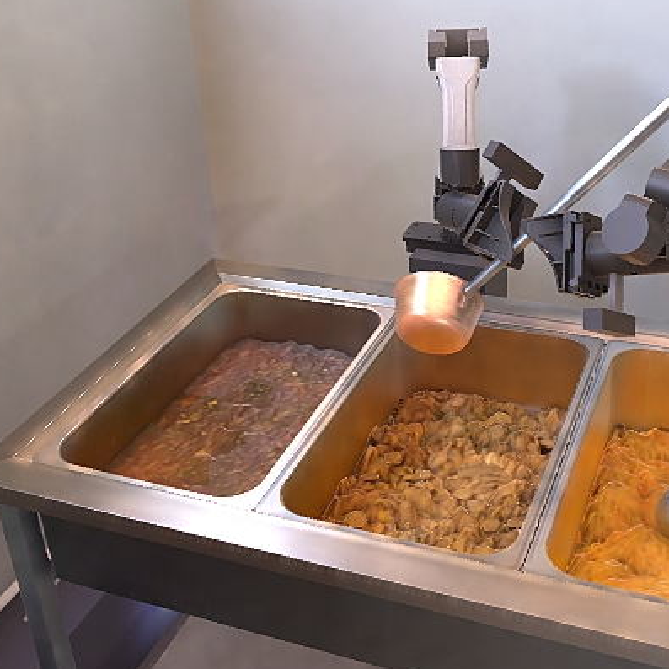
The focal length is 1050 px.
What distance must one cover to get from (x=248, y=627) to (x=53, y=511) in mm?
292

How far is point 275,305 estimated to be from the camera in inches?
69.77

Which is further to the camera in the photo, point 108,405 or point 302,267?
point 302,267

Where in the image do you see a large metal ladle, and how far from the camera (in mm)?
[452,321], 1368 mm

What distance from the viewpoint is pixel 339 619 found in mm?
1301

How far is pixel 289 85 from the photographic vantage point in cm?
215.8

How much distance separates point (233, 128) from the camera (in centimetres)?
226.8

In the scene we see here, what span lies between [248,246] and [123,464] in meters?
0.951

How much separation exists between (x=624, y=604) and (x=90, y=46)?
136.2cm

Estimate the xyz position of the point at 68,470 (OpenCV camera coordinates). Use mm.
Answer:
(-339, 173, 1361)

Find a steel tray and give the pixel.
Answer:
(216, 310)

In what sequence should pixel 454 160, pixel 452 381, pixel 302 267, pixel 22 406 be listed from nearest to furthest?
pixel 454 160, pixel 452 381, pixel 22 406, pixel 302 267

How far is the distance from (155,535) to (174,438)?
0.341 m

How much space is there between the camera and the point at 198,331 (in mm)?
1728

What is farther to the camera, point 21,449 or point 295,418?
point 295,418

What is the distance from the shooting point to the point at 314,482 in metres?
1.406

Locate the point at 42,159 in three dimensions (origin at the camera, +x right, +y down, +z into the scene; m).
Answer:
(-0.508, -0.306, 1.834)

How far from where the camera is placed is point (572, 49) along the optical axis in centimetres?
187.8

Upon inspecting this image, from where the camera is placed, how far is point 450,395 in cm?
169.5
